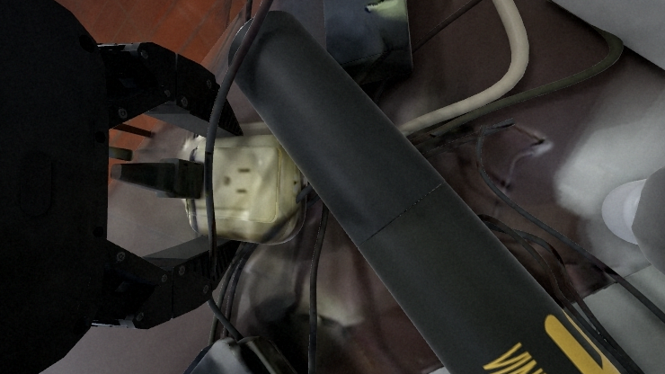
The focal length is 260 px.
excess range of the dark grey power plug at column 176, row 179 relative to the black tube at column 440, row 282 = 2.6 in
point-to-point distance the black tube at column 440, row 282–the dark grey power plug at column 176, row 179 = 6.0 in
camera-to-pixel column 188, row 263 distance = 5.0 in
